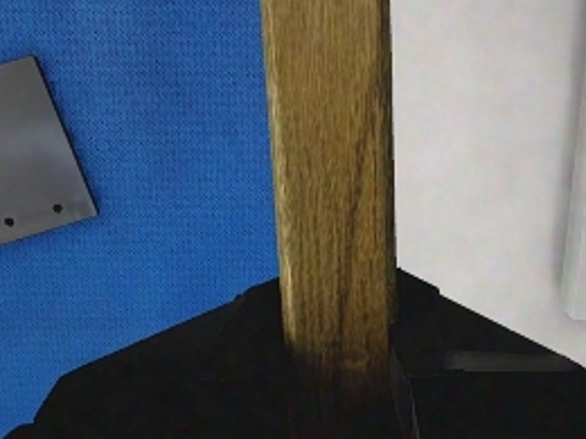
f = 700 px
### Quick one: how much further out is the spot at [323, 77] than the spot at [573, 370] (cm)? Digits only.
2.1

### Tell me the distance between the camera and the spot at [334, 392]. Answer in cm. Digits only.
11.0

### Let me know whether the spot at [199, 61] is farther from the camera than 10 centimetres. Answer yes or no.
yes

### Depth reading at the spot at [116, 138] (cm)? Digits only.
27.5

### Depth of the spot at [66, 237] from the viewer (cm)? Digits only.
28.6

### Find the distance between the spot at [120, 158] and the camera. Answer in cm. Digits only.
27.7

